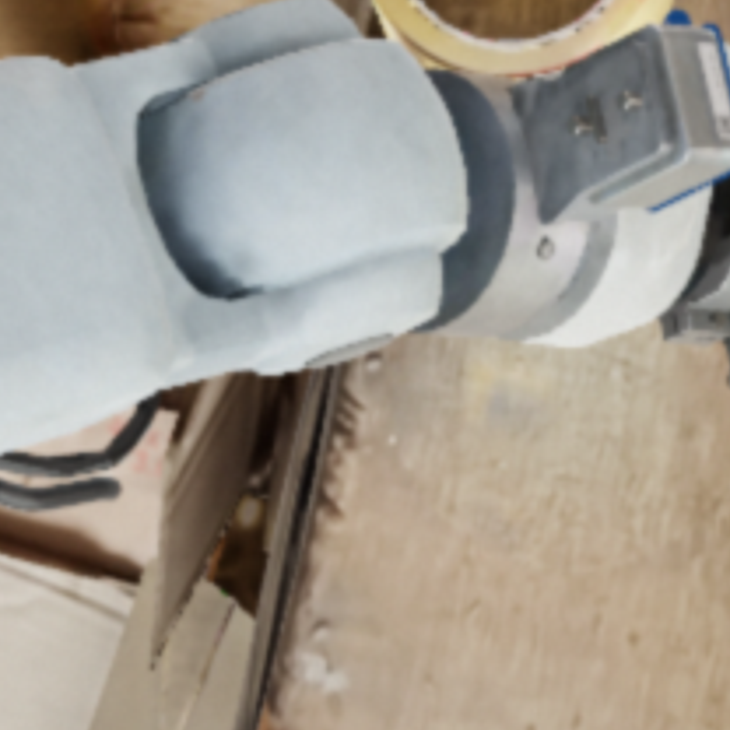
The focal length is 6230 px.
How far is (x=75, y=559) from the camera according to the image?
90.70 inches

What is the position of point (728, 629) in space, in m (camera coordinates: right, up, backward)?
(0.117, -0.085, -2.007)

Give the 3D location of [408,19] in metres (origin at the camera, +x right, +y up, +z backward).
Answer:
(0.014, 0.112, -2.024)

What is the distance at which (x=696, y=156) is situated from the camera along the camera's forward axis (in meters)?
1.707

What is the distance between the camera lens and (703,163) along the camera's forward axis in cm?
171.1

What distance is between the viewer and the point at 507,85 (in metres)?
1.760

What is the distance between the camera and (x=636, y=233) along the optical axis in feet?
5.801

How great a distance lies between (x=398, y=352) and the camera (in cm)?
204.3

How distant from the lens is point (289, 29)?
170.3 centimetres

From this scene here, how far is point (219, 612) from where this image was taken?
2234mm

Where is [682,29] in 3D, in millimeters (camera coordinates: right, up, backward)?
(88, 93, -1720)

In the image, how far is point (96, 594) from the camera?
7.532 ft
